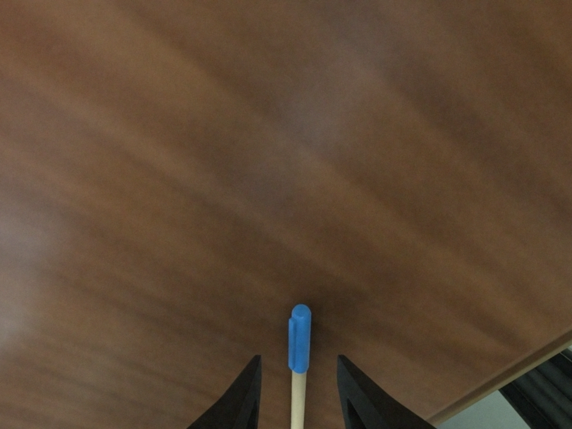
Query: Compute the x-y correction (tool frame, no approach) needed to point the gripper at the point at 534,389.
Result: Right: 31.0 cm, then down: 16.7 cm
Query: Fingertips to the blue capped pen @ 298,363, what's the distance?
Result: 0.9 cm
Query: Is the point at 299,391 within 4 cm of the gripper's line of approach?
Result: Yes
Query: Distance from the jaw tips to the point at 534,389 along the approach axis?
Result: 14.9 cm
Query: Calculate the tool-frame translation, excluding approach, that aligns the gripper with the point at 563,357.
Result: Right: 32.7 cm, then down: 11.4 cm
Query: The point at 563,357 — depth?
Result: 24.0 cm
